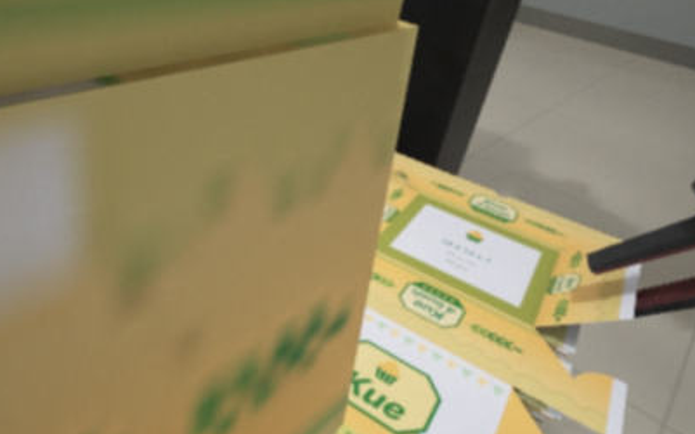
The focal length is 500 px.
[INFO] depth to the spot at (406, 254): 17.8 in
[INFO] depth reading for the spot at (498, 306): 16.5 in
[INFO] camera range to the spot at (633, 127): 76.7 in
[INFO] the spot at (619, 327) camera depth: 39.8 in
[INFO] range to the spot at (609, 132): 73.4 in
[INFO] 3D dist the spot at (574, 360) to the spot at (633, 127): 52.3 in
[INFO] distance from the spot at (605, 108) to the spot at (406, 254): 75.7 in
